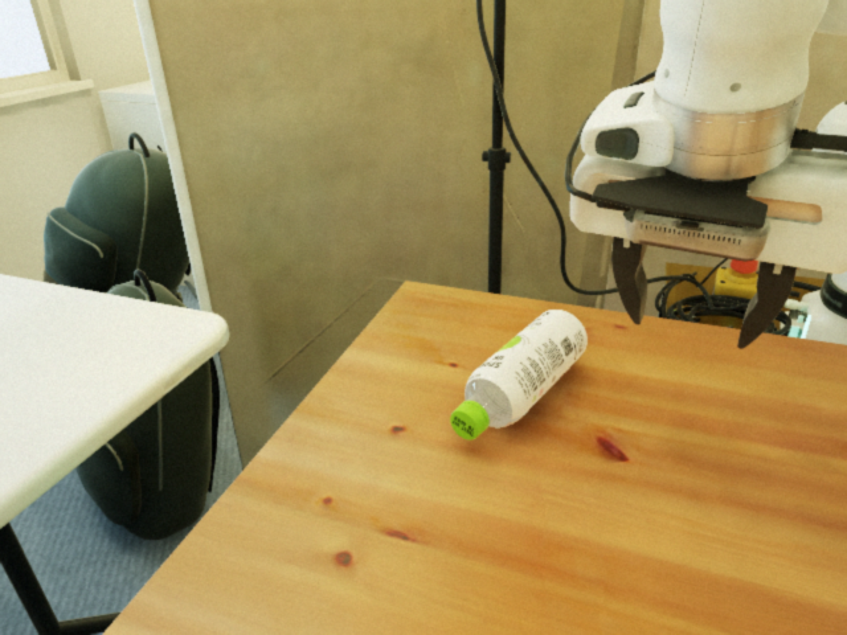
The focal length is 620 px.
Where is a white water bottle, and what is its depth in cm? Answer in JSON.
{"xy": [526, 375], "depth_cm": 56.3}
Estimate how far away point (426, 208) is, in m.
1.216
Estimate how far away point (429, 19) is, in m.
1.052
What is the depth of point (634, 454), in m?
0.545
